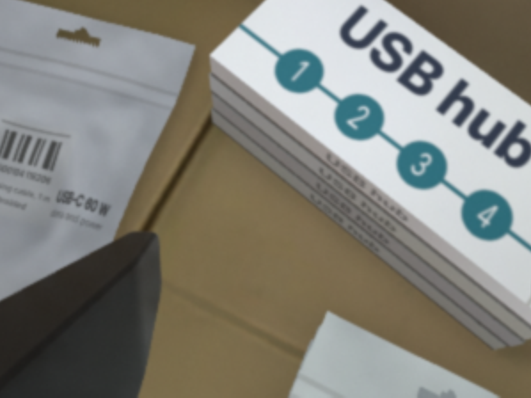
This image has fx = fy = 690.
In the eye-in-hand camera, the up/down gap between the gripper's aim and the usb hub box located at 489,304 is 9.7 centimetres down.
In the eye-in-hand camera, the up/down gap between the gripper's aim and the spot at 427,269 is 9.2 centimetres down.
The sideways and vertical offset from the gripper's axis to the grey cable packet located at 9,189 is 13.8 centimetres to the left and 7.0 centimetres down.
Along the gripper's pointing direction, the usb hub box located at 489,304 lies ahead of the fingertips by 14.2 centimetres.
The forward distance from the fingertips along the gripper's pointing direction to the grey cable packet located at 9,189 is 19.6 centimetres.
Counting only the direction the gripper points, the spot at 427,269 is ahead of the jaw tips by 16.2 centimetres.
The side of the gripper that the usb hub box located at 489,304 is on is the right.
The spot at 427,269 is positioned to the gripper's right.
